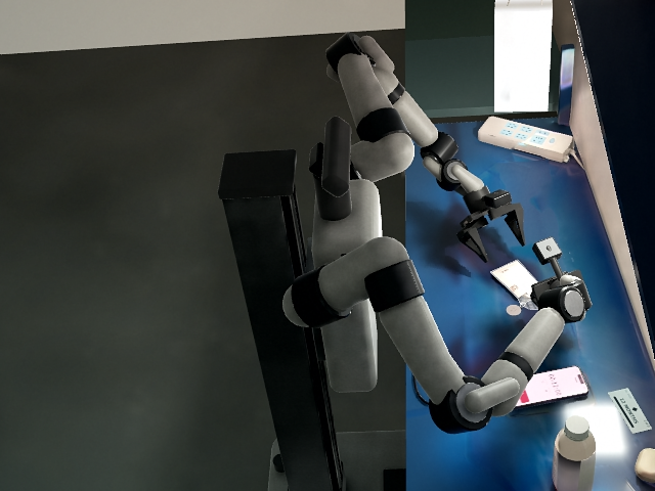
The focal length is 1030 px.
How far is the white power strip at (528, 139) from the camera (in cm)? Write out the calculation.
Physical span: about 23.6 cm
Endpoints: (481, 127), (575, 152)
Span in pixels = sqrt((575 - 481)^2 + (152 - 127)^2) = 97 px
Depth = focal length * physical span / span in pixels = 1030 * 23.6 / 97 = 250.6 cm
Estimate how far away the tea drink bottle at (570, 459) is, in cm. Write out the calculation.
Physical span: about 7.1 cm
Endpoints: (552, 458), (595, 461)
Span in pixels = sqrt((595 - 552)^2 + (461 - 458)^2) = 43 px
Depth = focal length * physical span / span in pixels = 1030 * 7.1 / 43 = 170.1 cm
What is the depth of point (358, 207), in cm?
181.3
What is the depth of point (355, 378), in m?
1.995
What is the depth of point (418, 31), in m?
2.937
